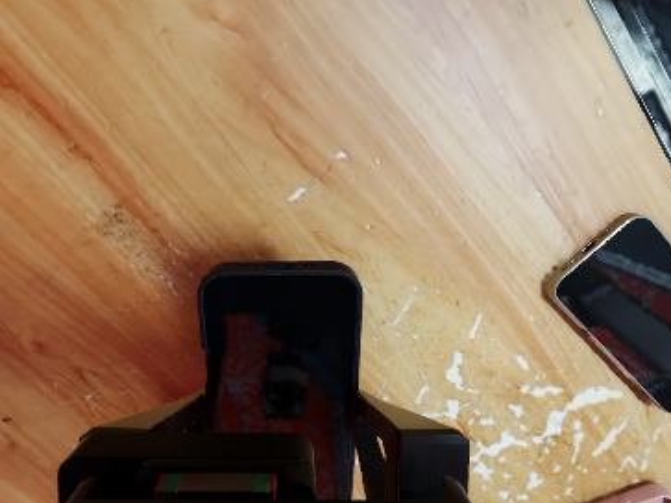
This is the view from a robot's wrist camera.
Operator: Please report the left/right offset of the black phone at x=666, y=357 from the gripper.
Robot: Right: 25.1 cm.
